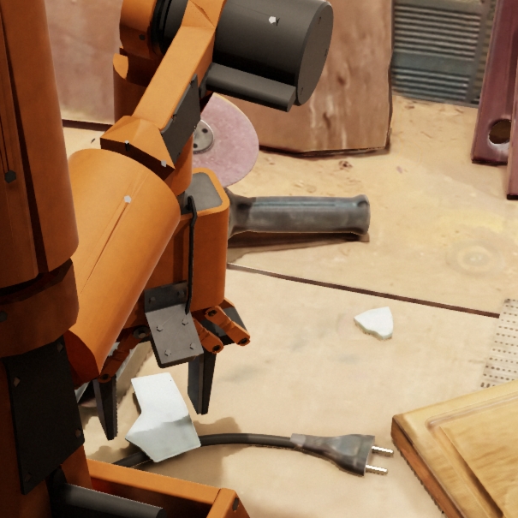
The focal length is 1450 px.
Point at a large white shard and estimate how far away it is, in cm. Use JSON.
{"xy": [161, 435], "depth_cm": 99.5}
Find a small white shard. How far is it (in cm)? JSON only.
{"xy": [380, 323], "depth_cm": 110.0}
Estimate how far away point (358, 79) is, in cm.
124.9
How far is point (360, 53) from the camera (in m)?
1.236
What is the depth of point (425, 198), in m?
1.234
